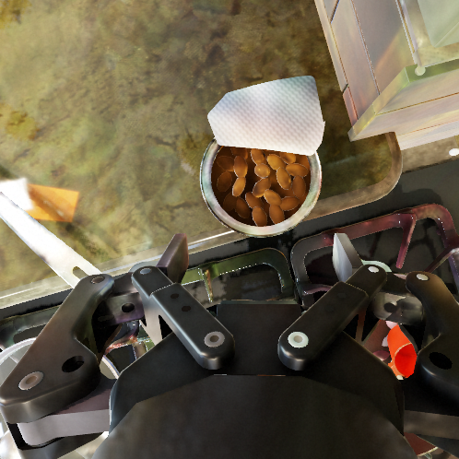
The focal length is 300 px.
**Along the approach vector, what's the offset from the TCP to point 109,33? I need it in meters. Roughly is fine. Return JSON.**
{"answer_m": 0.14}

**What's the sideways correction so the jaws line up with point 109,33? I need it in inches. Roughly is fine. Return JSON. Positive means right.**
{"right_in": -6}

